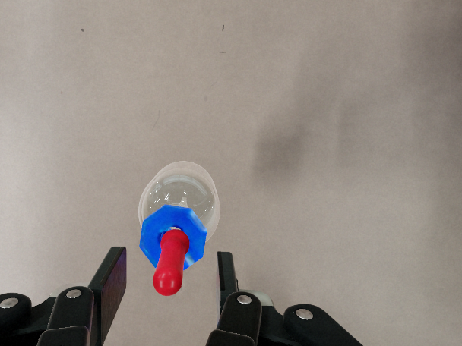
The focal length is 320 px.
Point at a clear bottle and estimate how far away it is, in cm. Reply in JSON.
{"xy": [197, 210], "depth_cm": 20.4}
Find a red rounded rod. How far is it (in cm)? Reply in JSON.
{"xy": [177, 245], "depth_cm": 16.0}
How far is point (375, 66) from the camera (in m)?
0.27
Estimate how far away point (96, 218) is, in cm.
28.2
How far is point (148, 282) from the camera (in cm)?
28.6
